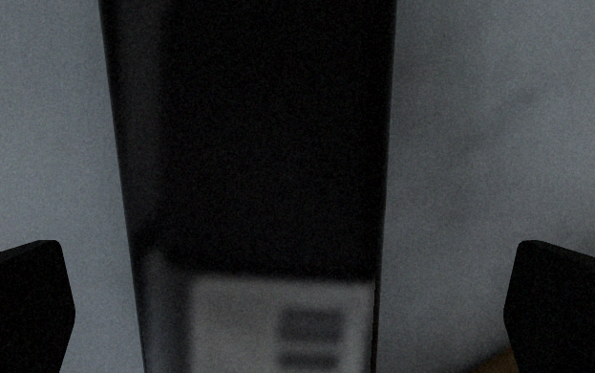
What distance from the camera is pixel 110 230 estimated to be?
0.455 ft

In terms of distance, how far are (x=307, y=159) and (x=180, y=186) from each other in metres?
0.020

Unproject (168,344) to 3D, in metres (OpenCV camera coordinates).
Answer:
(-0.022, 0.027, 0.090)

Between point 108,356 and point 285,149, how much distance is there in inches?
4.24

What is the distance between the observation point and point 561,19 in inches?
4.82

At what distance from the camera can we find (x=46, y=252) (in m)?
0.069

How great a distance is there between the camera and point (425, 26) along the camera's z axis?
0.122 meters

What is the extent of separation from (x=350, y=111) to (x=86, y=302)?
0.107m

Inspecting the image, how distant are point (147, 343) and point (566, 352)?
2.58 inches

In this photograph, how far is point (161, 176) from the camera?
0.079 m

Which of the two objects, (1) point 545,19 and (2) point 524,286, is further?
(1) point 545,19

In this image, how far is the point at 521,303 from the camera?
0.239ft

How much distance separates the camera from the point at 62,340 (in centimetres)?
7.4

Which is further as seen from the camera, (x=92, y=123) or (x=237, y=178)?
(x=92, y=123)

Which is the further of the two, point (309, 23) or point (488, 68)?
point (488, 68)

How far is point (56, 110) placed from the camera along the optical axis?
127mm

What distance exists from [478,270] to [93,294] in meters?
0.108

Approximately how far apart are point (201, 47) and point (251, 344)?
51 mm

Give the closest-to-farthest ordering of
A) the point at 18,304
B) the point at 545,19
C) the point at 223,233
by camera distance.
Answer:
the point at 18,304 → the point at 223,233 → the point at 545,19

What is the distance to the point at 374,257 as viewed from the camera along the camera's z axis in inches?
3.39

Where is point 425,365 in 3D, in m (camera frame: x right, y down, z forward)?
(0.038, 0.053, 0.157)

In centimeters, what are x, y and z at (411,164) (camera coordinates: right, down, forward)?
(2.9, -0.6, 13.4)

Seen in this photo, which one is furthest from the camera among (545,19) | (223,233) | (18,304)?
(545,19)
